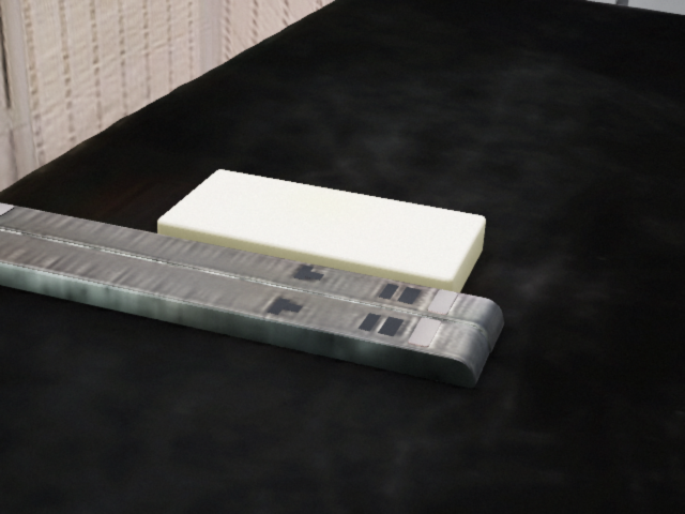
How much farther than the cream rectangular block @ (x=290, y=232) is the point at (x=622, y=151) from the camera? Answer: 7.3 inches
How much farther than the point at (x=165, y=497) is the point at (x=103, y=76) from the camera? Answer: 26.3 inches
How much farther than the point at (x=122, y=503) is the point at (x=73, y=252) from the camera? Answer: 5.8 inches
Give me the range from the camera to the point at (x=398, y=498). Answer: 17.4 inches
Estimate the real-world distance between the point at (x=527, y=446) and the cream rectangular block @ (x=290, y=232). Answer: 6.9 inches
